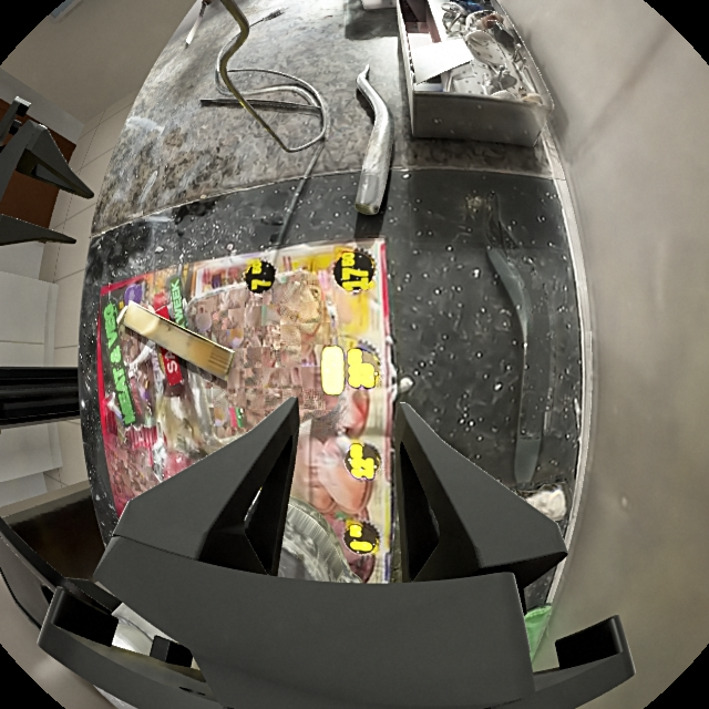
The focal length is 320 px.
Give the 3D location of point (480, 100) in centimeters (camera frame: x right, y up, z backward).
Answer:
(8.5, 17.1, -15.2)

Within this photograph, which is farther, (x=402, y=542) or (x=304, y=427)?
(x=304, y=427)

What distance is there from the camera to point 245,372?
0.710 feet

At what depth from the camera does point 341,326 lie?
8.12 inches

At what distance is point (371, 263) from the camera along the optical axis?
8.06 inches

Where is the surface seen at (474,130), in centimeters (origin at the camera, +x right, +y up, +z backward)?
(9.1, 17.0, -18.5)

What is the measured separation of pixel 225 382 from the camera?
0.219 metres

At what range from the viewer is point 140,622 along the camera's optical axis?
6.07 inches

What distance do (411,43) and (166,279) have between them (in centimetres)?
32.2

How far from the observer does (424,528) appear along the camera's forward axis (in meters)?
0.089

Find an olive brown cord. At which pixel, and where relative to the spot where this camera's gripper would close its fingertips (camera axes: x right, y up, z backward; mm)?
(225, 78), offset (-53, 140, 28)

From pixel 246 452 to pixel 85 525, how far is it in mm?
1514

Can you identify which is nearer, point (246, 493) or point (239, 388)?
point (246, 493)

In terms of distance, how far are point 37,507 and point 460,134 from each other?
4.954ft

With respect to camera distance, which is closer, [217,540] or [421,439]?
[217,540]

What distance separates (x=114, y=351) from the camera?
0.786ft

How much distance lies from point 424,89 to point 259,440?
297mm

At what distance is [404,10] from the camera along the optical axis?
192mm

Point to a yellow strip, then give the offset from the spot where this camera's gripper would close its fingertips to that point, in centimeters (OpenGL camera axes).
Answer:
[154,328], offset (-16.5, 4.4, -10.9)

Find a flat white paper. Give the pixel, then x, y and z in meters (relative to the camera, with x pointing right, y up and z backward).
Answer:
(435, 61), at (0.062, 0.221, -0.159)
